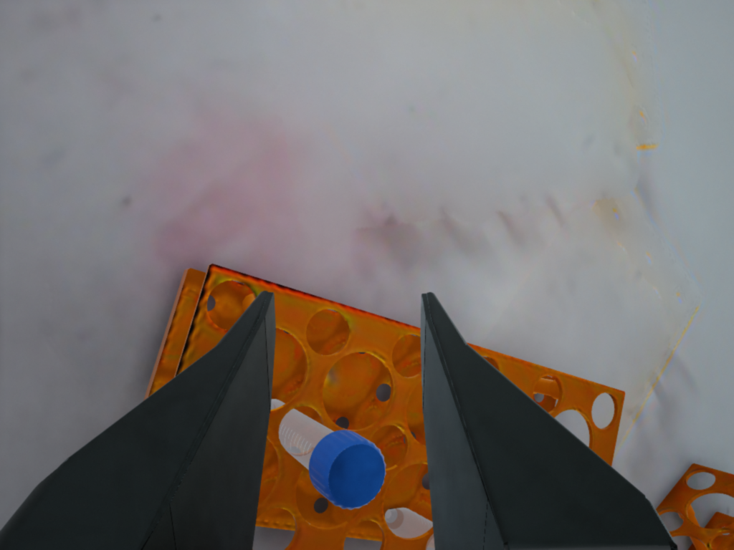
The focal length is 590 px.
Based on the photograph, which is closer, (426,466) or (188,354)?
(188,354)

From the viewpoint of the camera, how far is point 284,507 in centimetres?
21.5

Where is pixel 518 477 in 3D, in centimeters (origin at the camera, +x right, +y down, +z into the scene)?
(2.0, 2.7, 7.9)

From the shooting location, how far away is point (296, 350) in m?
0.27

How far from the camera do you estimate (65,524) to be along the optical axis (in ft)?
0.24

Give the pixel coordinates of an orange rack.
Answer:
[707,541]

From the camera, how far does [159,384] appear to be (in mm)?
239

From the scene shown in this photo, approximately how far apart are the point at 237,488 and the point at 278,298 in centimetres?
11.1

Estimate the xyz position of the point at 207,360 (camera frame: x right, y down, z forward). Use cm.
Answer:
(-3.0, 1.6, 10.9)

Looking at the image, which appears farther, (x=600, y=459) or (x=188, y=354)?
(x=188, y=354)

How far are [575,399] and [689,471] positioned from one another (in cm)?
18.5

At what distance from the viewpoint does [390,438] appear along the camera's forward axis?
0.29 metres

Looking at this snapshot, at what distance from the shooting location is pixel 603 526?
0.07 meters

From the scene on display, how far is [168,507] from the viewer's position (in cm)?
7.6

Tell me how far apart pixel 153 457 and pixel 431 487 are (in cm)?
6.5

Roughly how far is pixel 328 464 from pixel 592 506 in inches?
4.28

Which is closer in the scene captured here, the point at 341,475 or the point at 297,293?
the point at 341,475

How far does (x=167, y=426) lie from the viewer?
0.298 ft
